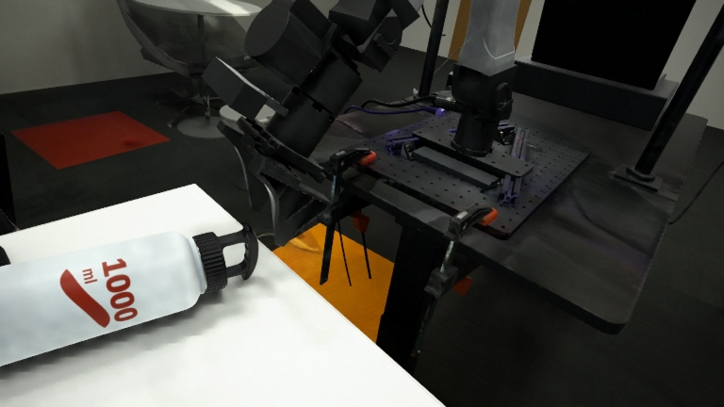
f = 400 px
**Estimate how far the black bottle lid @ (206,245) lies from the white water bottle @ (142,265) in the physical scene. (in inches) Leave out the unit.**
2.7

**Give the depth of the black bottle lid @ (206,245) relative to the camera. (in inches) Leave out the unit.**
17.8

**Which sits in front relative to the camera, the surface at (615,350) or the white water bottle @ (142,265)?**
white water bottle @ (142,265)

**ok so the surface at (48,268) and the surface at (691,347), which one is further away from the camera in this shot**
surface at (691,347)

**How far are the surface at (579,289) and the surface at (579,76) from each other (inches)? Leave out the unit.**
33.6

**closer to camera: the surface at (652,389) or the surface at (579,76)?**
surface at (579,76)

